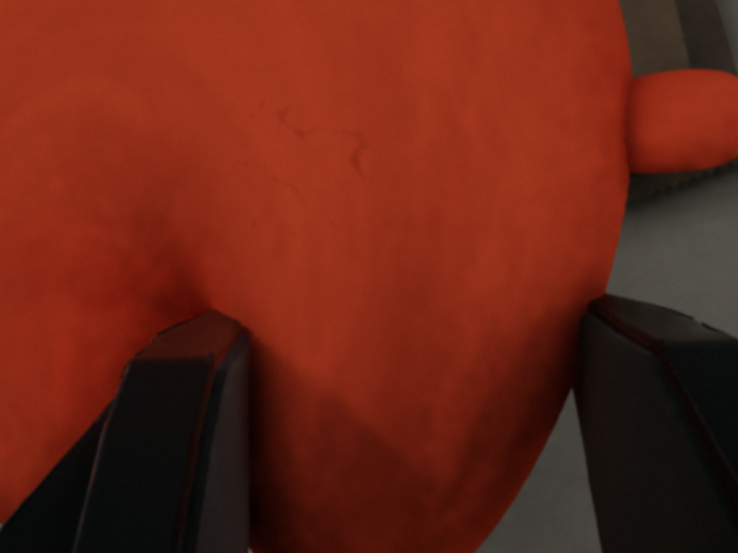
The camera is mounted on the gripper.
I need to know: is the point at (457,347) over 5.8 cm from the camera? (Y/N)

Y.

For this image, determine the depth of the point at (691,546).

Roughly 6.5 cm.

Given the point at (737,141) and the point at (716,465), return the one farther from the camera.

The point at (737,141).

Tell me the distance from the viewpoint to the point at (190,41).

Roughly 9.2 cm.

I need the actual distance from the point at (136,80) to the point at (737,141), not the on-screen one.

Roughly 5.9 cm.

